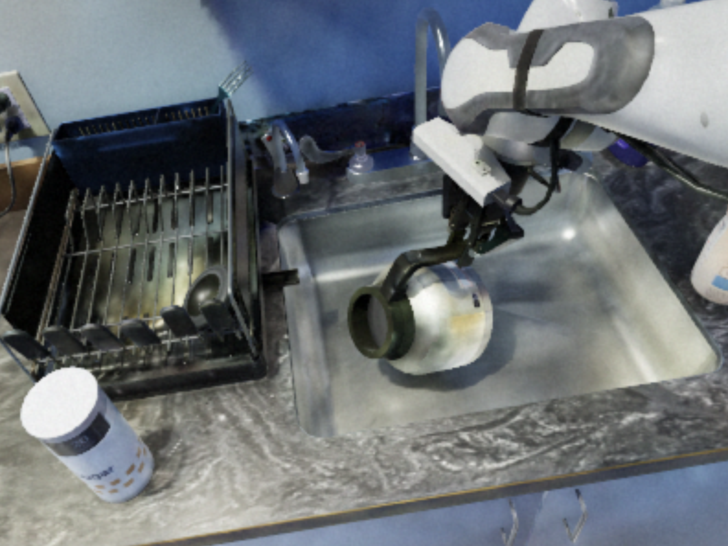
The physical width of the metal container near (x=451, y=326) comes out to 200 mm.
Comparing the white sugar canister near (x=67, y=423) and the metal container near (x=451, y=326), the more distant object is the metal container.
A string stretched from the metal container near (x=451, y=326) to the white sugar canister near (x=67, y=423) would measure 477 mm.
